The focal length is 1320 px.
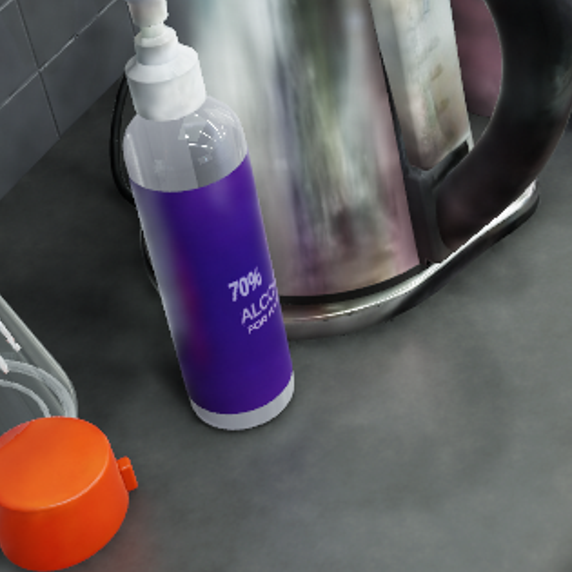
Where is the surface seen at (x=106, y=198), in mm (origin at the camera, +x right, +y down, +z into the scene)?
(-98, -48, 727)

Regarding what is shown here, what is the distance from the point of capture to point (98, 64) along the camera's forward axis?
0.804m

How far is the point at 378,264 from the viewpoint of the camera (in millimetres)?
599

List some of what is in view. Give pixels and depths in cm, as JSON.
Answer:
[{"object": "purple pump bottle", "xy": [216, 211], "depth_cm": 50.2}, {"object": "small orange cap", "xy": [37, 500], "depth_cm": 51.9}]

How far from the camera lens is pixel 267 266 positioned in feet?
1.770

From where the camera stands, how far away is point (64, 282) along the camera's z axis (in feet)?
2.221

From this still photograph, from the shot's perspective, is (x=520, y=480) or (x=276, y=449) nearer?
(x=520, y=480)

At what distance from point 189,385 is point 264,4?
0.165 meters

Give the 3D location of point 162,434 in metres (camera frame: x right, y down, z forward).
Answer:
(-0.053, 0.064, 0.585)

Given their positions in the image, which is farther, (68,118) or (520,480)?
(68,118)

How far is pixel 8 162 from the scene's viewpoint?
742 mm

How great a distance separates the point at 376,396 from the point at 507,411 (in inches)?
2.28

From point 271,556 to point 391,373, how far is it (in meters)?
0.107

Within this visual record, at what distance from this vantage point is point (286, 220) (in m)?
0.584

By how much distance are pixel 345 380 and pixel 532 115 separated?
153 mm

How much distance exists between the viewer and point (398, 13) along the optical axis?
1.729 feet

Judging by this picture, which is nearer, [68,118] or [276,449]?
[276,449]

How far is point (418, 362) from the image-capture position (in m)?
0.594
